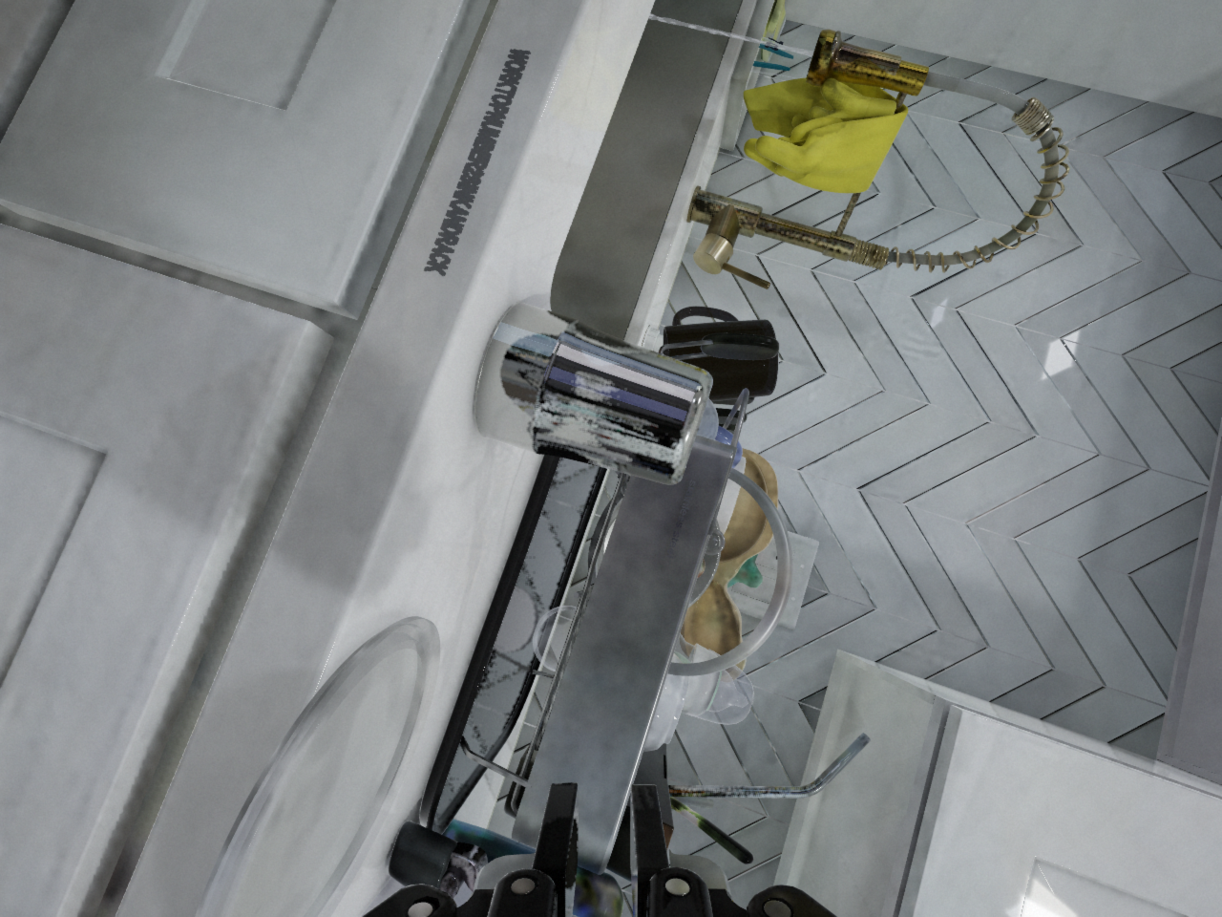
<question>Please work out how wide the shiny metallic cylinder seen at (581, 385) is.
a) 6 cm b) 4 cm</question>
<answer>a)</answer>
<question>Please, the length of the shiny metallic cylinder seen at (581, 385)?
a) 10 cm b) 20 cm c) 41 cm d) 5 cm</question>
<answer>a)</answer>
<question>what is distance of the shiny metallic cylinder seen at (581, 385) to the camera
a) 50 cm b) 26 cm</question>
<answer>b)</answer>
